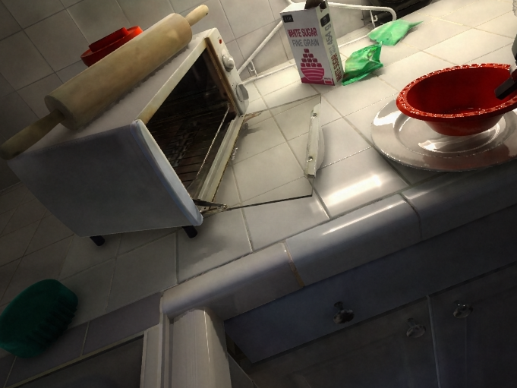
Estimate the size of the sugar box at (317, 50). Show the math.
True size ≈ 17.6 cm
Endpoints: (302, 2), (328, 85)
Apparent size = √((328 − 302)² + (85 − 2)²) = 87 px
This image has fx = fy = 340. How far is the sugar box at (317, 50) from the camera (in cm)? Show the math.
Distance from the camera = focal length × true size ÷ apparent size = 340 × 17.6 ÷ 87 = 68.8 cm
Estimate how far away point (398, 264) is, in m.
0.47
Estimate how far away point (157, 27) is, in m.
0.56
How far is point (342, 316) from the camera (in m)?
0.47
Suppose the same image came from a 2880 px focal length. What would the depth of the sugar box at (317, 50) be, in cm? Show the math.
Distance from the camera = focal length × true size ÷ apparent size = 2880 × 17.6 ÷ 87 = 582.6 cm
